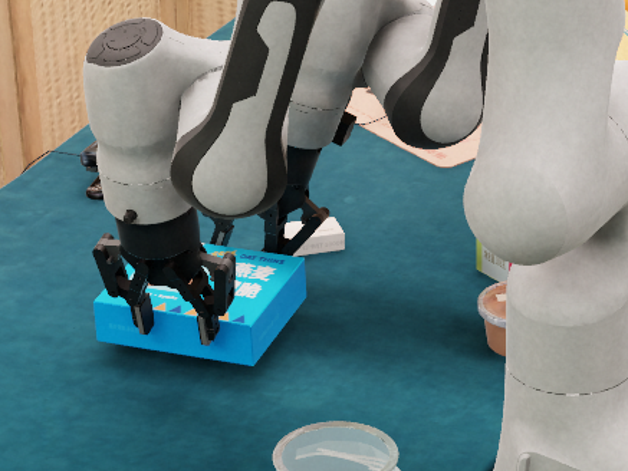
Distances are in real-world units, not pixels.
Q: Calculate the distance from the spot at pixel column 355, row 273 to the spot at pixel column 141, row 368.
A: Roughly 28 cm in a straight line.
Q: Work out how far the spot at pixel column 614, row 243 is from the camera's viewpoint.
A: 226 cm.
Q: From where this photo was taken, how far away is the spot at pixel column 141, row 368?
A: That's 264 cm.
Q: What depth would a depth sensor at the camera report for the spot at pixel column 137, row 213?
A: Looks like 245 cm.
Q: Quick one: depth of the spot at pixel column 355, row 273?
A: Looks like 279 cm.
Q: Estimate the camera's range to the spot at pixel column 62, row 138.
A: Close to 369 cm.
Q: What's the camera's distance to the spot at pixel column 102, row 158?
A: About 244 cm.
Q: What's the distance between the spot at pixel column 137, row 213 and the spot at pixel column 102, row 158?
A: Straight line: 6 cm.
